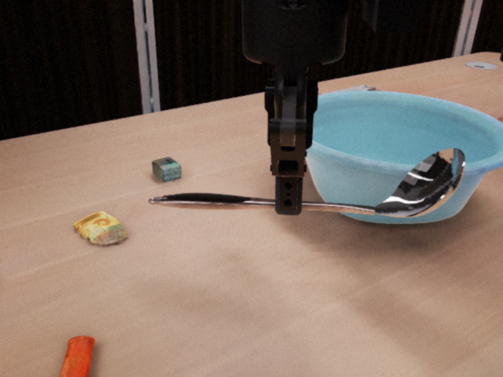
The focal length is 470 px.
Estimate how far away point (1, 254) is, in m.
0.459
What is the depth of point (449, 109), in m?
0.613
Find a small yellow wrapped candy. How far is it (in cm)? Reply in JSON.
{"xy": [108, 230], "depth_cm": 47.9}
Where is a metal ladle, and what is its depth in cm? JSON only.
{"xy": [436, 177], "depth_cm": 39.6}
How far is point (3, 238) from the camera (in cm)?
48.4
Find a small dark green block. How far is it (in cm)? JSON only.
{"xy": [169, 168], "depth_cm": 59.4}
